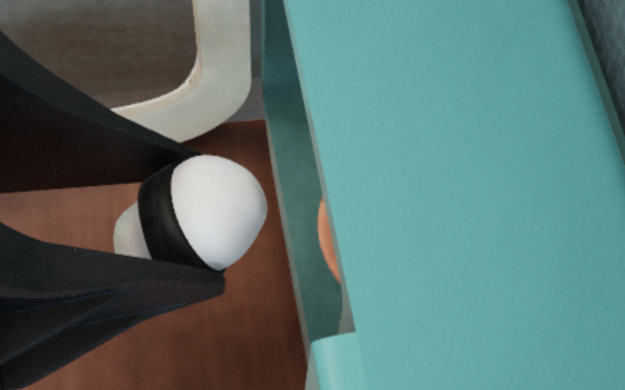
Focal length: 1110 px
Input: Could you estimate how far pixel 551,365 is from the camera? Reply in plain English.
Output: Somewhere near 28.8cm.
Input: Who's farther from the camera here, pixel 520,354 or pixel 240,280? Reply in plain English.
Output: I'd go with pixel 240,280.
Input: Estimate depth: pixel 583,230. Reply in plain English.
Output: I'd estimate 30.6cm.
